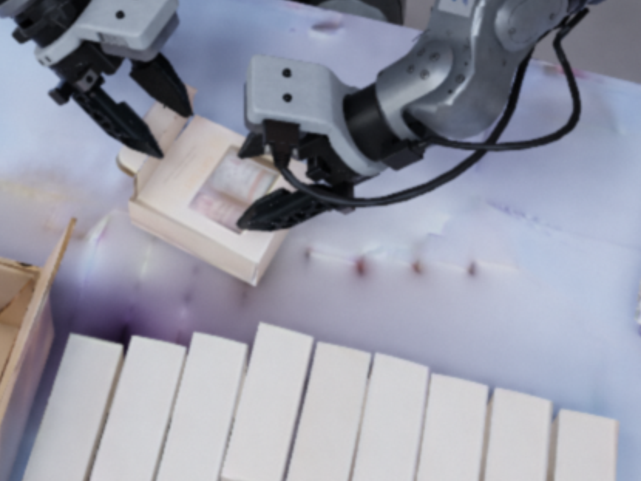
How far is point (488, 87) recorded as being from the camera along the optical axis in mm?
753

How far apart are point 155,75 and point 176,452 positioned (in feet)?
0.885

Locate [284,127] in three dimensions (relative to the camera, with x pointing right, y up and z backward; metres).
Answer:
(-0.023, 0.071, -0.761)

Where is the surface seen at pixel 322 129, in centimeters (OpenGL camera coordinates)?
(0.1, 7.1, -77.1)

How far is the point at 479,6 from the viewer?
74.3 cm

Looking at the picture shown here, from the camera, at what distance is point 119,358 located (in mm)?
745

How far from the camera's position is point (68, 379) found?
2.406ft

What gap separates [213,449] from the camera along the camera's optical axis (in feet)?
2.366

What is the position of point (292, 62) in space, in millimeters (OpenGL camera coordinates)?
(-18, 115, -779)

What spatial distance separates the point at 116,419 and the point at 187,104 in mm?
247

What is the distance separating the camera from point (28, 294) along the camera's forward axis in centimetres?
79.1

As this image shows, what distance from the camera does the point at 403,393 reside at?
0.751 m

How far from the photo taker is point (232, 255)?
860mm

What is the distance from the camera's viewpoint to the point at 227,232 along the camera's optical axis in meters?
0.859
